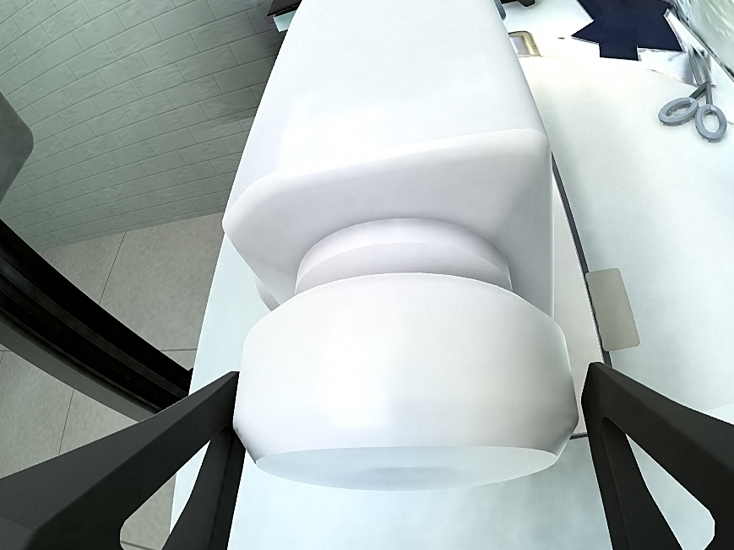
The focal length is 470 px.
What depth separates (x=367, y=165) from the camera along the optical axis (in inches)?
3.74

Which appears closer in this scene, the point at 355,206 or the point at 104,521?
the point at 104,521

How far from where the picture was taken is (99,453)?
6.8cm

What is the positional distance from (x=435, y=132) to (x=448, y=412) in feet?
0.180

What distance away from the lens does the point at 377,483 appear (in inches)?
4.62

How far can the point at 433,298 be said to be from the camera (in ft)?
0.271

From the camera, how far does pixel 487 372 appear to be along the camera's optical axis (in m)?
0.076

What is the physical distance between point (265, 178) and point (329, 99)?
2.7 cm

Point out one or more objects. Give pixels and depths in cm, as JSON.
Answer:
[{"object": "white sewing machine", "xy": [394, 126], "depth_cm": 9.6}, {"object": "scissors", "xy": [700, 73], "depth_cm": 35.6}]

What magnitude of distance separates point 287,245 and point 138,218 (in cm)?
179.1

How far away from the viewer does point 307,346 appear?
3.28 inches

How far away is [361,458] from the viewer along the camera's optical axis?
0.277 ft

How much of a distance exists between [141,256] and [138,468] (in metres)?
1.760

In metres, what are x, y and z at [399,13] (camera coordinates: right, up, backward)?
(0.009, 0.079, -0.126)

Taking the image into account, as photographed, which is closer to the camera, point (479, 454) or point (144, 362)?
point (479, 454)

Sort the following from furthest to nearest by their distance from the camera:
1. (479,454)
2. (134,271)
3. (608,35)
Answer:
1. (134,271)
2. (608,35)
3. (479,454)

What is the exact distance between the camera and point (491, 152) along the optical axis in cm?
8.9

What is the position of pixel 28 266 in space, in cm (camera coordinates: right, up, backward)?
(-41.1, 0.0, -46.3)
